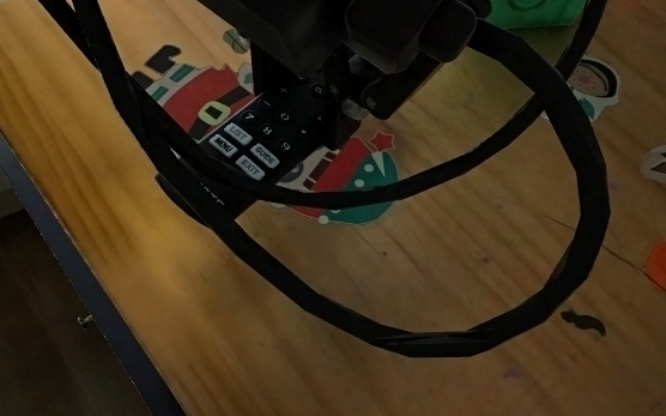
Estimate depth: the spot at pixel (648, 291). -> about 33.1 centimeters
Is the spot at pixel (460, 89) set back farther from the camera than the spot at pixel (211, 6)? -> yes
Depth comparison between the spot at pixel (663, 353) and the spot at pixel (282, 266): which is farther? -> the spot at pixel (663, 353)
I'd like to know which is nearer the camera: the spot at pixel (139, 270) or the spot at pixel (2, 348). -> the spot at pixel (139, 270)
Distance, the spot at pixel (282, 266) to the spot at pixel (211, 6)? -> about 5.6 centimeters
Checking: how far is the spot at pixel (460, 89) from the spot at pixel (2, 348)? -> about 116.8 centimeters
